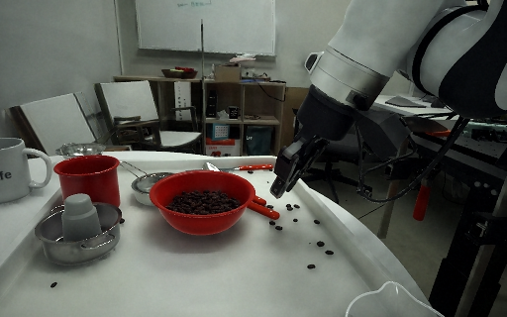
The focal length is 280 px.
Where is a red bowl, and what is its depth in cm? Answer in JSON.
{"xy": [165, 189], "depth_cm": 46.8}
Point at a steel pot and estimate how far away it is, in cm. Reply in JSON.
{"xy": [81, 254], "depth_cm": 34.3}
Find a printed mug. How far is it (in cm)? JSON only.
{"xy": [22, 183], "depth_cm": 49.5}
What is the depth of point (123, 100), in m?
1.841
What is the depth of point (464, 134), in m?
0.524
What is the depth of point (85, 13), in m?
1.785
